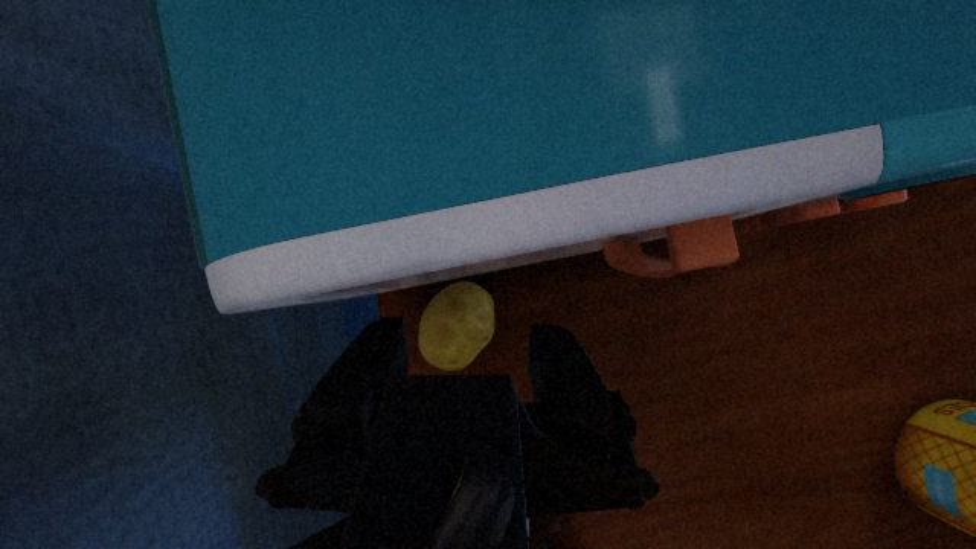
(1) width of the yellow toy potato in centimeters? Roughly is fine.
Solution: The yellow toy potato: about 5 cm.
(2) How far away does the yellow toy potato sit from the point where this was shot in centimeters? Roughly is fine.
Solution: Somewhere near 21 cm.
